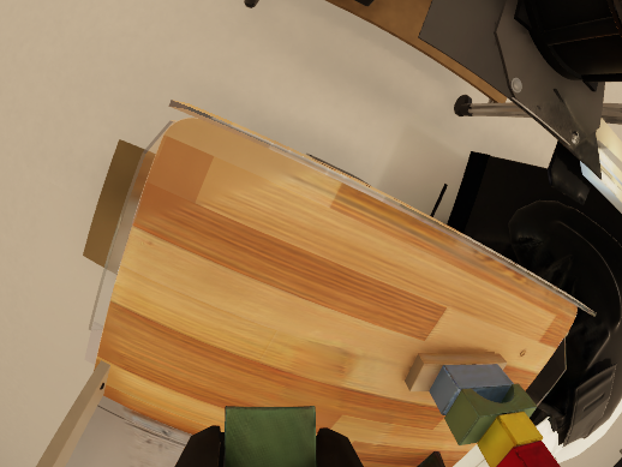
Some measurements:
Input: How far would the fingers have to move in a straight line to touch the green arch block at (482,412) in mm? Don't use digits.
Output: One hundred fifty-seven millimetres
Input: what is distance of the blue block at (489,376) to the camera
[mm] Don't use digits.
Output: One hundred ninety-nine millimetres
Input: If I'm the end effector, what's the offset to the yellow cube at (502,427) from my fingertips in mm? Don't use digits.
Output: One hundred forty-seven millimetres right; sixty-seven millimetres down; thirty-three millimetres forward
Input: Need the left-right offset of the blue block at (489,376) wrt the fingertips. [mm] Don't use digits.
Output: One hundred sixty-seven millimetres right
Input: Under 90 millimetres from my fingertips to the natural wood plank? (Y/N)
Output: N
